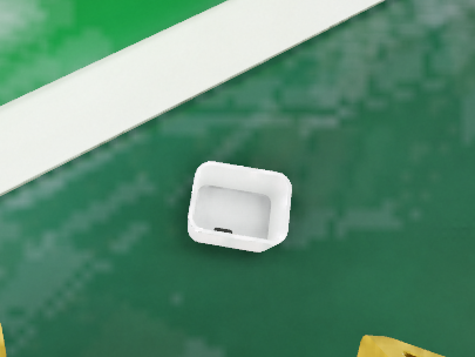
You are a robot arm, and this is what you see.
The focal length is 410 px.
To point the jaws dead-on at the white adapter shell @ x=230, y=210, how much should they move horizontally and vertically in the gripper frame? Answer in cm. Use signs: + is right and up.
2, -2
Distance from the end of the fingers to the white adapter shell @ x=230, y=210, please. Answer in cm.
10
